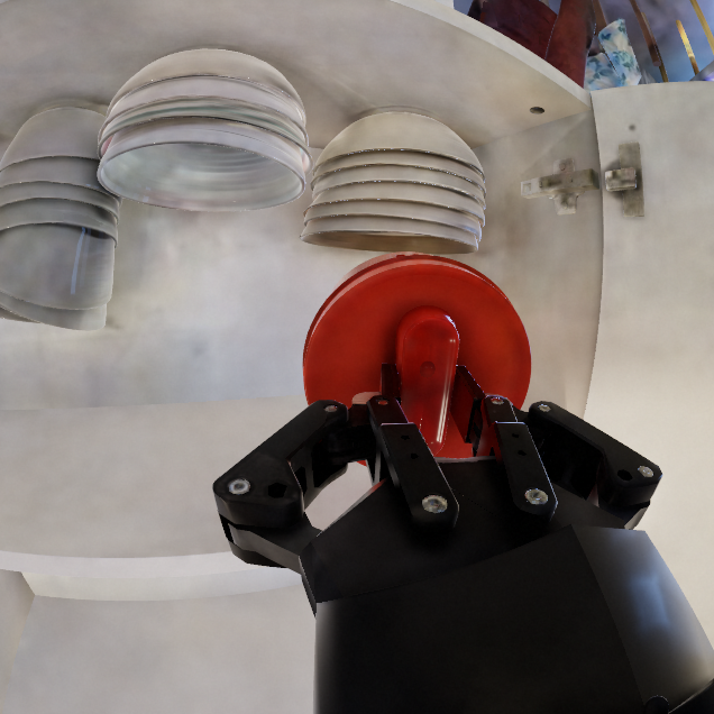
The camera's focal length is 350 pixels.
Measure the cream bowl at x=459, y=222 to the surface at x=501, y=516, straight line. Use inches.
10.1
How far from the camera would you say the cream bowl at x=459, y=222 is, in inches?
10.8
The surface at x=346, y=463 — depth, in inches?
4.9
the depth at the surface at x=660, y=394, in inches?
8.1
The surface at x=390, y=261 — depth, in inches?
6.4
Could you check which is nearer to the camera, the surface at x=604, y=642 or the surface at x=550, y=56?
surface at x=604, y=642
Answer this for the image: the surface at x=519, y=385 closer to the camera than the surface at x=501, y=516?
no
Next, the distance between the surface at x=346, y=463 and the surface at x=660, y=394. Use inches.
10.2
